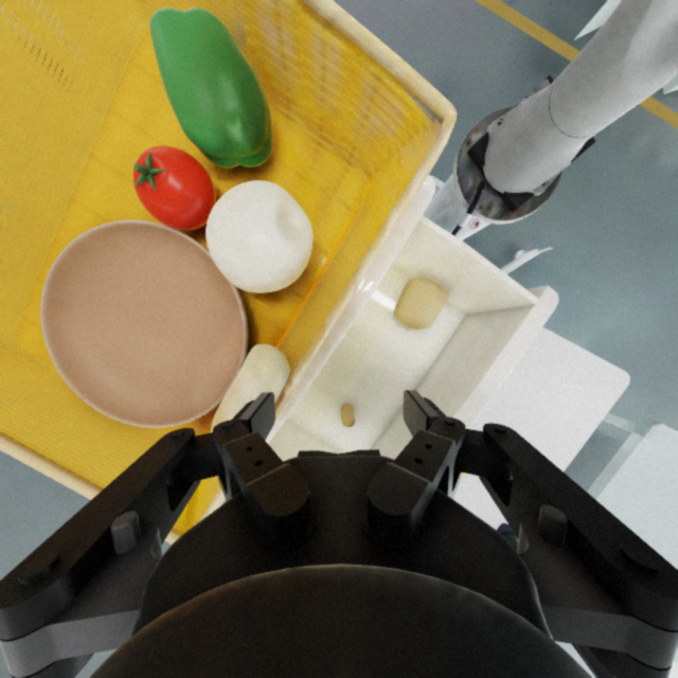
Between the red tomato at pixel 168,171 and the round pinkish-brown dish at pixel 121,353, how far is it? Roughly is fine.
7 inches
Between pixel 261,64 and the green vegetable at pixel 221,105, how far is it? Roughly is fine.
3 inches
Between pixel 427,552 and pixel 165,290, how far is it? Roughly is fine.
11 inches
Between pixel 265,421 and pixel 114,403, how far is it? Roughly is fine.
9 inches
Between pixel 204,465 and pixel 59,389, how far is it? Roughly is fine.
11 inches
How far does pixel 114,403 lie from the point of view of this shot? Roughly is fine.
9 inches
